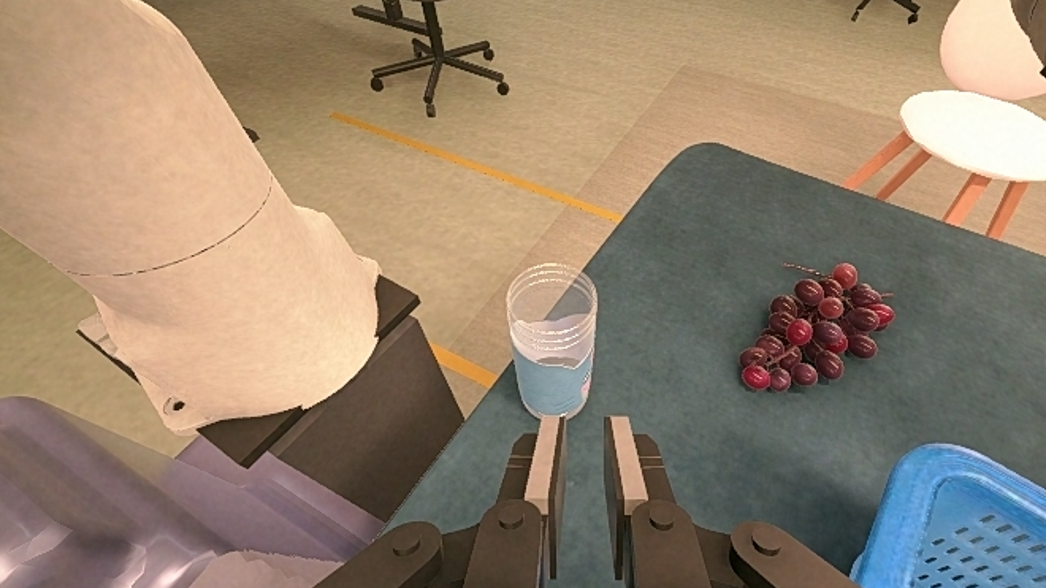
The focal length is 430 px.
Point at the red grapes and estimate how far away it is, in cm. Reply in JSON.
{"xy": [804, 328], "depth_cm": 33.7}
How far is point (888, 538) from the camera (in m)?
0.189
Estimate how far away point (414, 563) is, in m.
0.075
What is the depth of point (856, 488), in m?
0.303
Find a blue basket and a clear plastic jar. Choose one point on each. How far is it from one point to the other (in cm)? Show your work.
Blue basket: pixel (908, 506), depth ≈ 19.6 cm
Clear plastic jar: pixel (553, 309), depth ≈ 30.2 cm
Gap in the image plane ≈ 19.0 cm
Depth gap = 30.2 − 19.6 = 10.6 cm
Distance = √(gap in the image plane² + depth gap²) = √(19.0² + 10.6²) = 21.8 cm
